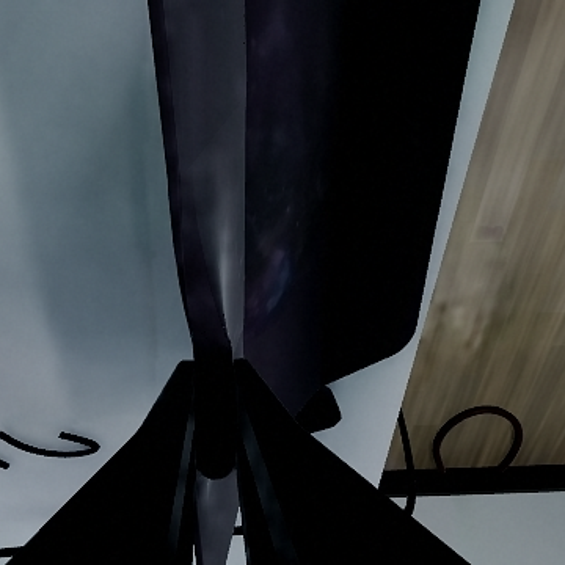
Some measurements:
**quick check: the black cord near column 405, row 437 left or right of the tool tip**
right

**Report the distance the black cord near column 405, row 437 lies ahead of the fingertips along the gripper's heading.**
22.6 centimeters

